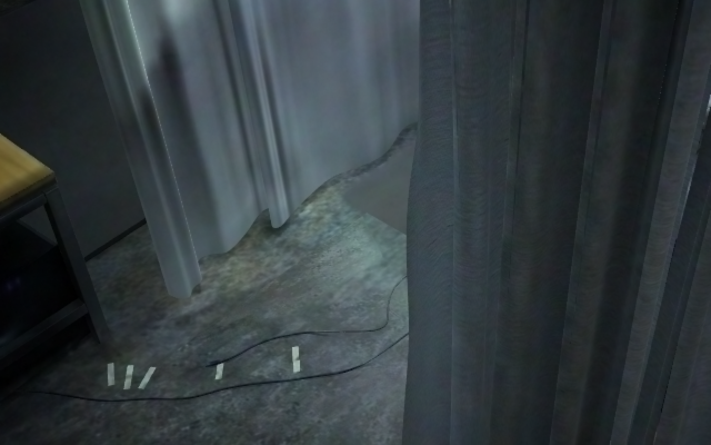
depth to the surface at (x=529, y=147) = 1.47 metres
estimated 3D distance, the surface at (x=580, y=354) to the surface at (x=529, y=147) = 0.40 metres
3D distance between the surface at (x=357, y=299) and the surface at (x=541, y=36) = 2.31 metres
